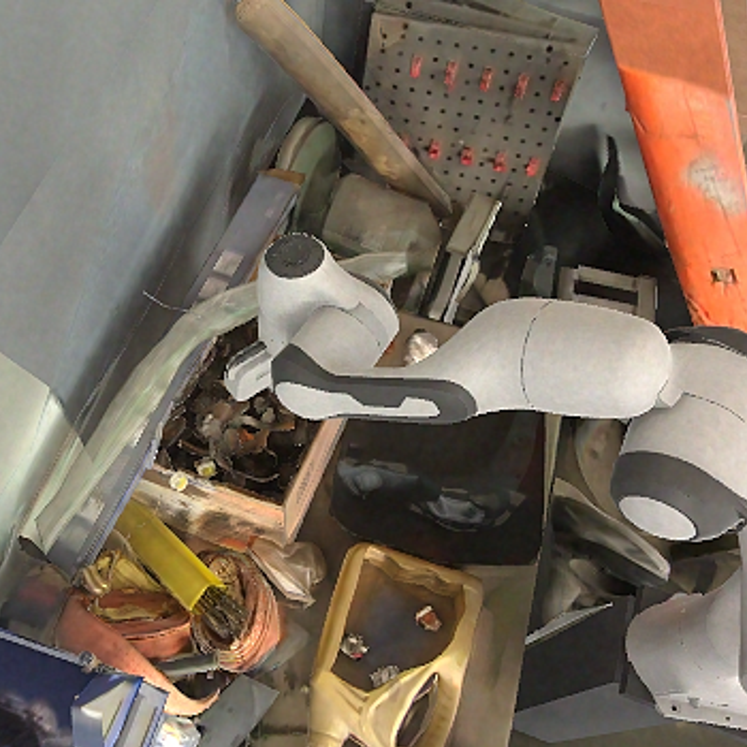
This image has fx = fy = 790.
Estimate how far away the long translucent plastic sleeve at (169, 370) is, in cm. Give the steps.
Real size ≈ 41.8 cm
Edges: (36, 522), (248, 281)
Size in the image = √((248 − 36)² + (522 − 281)²) = 321 px
Depth = focal length × real size ÷ size in the image = 790 × 41.8 ÷ 321 = 102.9 cm
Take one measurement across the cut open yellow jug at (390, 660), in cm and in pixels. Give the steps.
Real size ≈ 20.9 cm
Edges: (318, 642), (463, 679)
Size in the image = √((463 − 318)² + (679 − 642)²) = 150 px
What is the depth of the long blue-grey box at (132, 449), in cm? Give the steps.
Real size ≈ 33.0 cm
Edges: (61, 569), (193, 350)
Size in the image = √((193 − 61)² + (569 − 350)²) = 256 px
Depth = focal length × real size ÷ size in the image = 790 × 33.0 ÷ 256 = 101.8 cm
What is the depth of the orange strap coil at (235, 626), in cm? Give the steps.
Real size ≈ 17.3 cm
Edges: (235, 550), (235, 672)
Size in the image = 672 − 550 = 122 px
Depth = focal length × real size ÷ size in the image = 790 × 17.3 ÷ 122 = 112.0 cm
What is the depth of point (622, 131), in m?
1.95
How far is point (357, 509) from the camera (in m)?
1.23
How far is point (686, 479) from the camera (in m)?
0.67
